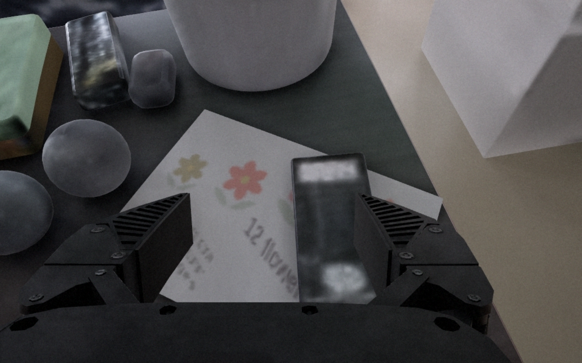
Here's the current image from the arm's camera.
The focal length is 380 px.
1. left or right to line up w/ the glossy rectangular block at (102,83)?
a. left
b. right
a
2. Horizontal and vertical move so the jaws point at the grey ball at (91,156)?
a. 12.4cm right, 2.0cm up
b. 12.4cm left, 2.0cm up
b
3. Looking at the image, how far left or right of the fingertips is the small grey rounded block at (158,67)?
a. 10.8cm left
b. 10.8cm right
a
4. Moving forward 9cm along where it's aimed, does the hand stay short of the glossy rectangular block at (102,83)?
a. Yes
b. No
a
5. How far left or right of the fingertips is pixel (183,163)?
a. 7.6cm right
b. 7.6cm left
b
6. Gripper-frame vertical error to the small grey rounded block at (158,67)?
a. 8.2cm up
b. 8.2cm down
a
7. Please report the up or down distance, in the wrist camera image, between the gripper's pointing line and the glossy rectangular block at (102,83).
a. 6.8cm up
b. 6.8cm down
a
